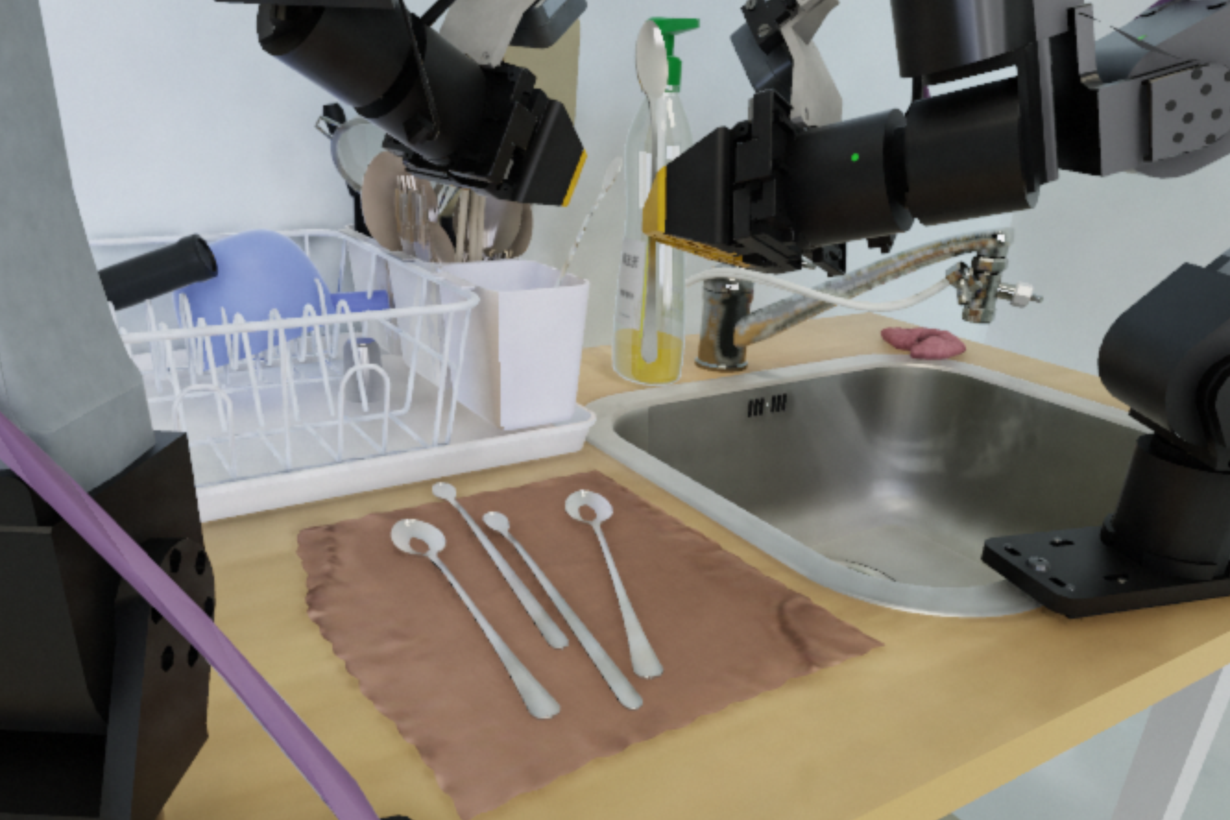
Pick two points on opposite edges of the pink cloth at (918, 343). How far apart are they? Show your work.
True size ≈ 7.1 cm
Edge pixels: (890, 343), (964, 343)
Size in pixels = 964 − 890 = 74 px
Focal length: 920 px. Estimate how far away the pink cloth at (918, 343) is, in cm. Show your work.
Distance = focal length × true size ÷ size in pixels = 920 × 7.1 ÷ 74 = 88.3 cm
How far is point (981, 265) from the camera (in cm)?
67.6
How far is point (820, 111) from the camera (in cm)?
46.4
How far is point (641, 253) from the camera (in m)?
0.76
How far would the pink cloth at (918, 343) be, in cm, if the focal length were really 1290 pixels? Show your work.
Distance = focal length × true size ÷ size in pixels = 1290 × 7.1 ÷ 74 = 123.8 cm
